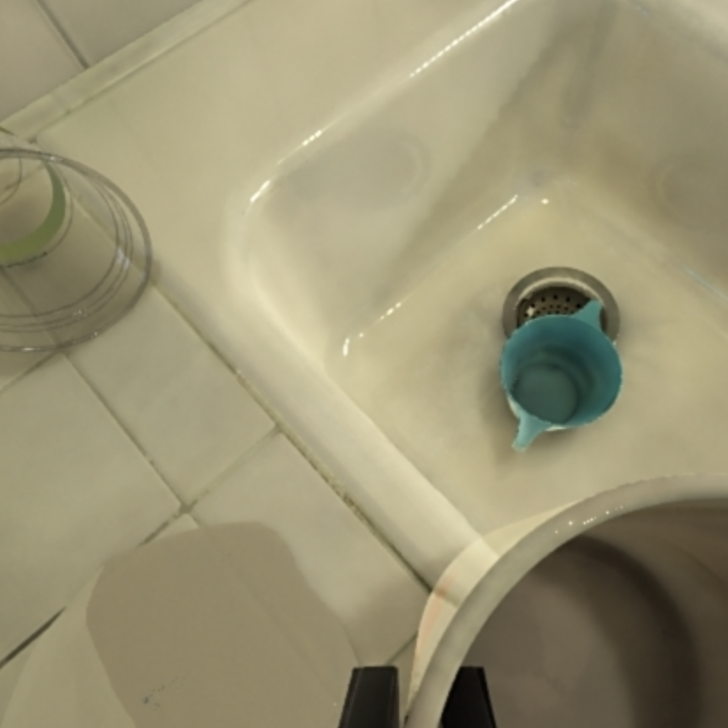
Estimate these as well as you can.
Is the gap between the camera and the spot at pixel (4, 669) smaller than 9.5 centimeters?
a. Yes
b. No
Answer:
b. No
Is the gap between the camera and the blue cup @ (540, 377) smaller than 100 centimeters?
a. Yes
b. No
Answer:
a. Yes
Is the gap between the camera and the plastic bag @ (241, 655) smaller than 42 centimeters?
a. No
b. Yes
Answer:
b. Yes
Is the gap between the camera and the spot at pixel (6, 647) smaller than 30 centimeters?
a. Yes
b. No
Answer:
a. Yes
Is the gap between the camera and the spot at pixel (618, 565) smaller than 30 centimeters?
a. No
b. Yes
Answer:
b. Yes
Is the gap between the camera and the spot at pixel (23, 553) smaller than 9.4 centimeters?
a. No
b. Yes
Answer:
a. No
